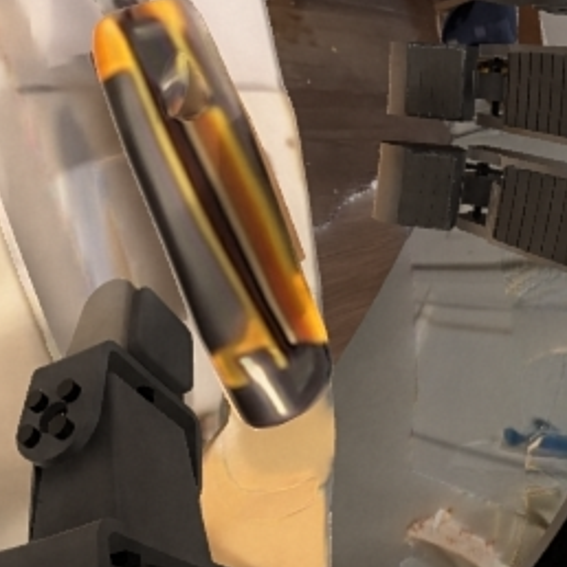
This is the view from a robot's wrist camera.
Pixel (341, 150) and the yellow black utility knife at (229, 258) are 143.7 cm apart.
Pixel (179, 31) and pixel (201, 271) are 7.9 cm apart.
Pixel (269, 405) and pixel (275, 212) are 6.7 cm apart.
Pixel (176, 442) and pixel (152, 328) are 2.3 cm apart.
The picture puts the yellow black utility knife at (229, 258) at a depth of 15.4 cm.
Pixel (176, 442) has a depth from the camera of 8.8 cm.
